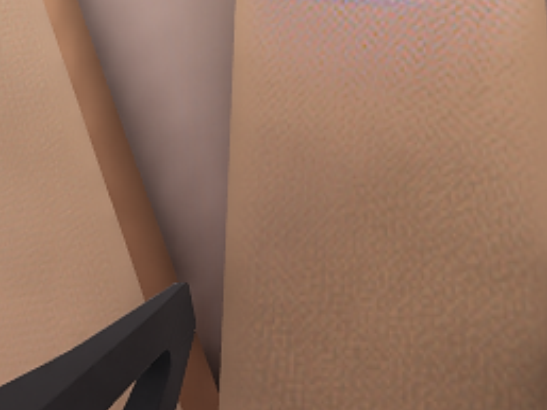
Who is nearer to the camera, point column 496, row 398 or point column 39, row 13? Point column 496, row 398.
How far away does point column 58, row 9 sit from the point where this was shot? 7.1 inches.
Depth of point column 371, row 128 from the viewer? 4.5 inches.
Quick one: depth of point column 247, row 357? 4.9 inches.
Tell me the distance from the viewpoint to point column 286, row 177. 4.8 inches.
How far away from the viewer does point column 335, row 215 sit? 4.6 inches.
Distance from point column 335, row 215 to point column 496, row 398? 2.1 inches.
